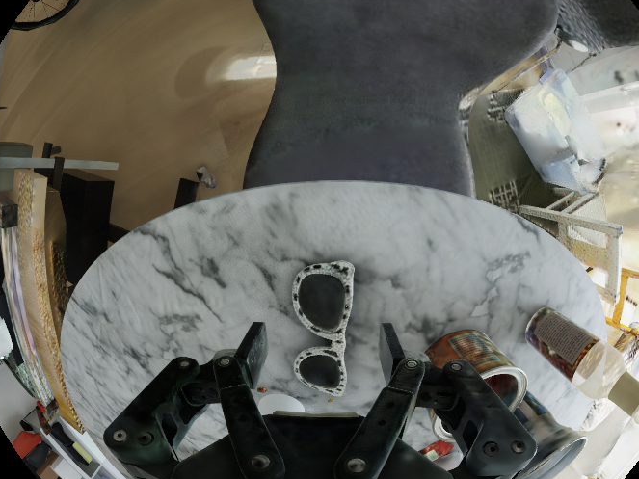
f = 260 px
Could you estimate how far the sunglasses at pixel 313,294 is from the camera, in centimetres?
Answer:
18.3 cm.
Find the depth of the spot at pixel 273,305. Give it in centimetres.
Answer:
19.9 cm.
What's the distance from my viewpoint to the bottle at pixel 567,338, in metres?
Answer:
0.140 m.
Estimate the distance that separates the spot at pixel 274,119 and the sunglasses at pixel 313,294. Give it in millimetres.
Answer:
380 mm.
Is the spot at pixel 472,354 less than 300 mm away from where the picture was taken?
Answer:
Yes.
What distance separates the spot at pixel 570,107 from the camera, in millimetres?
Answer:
621 mm.
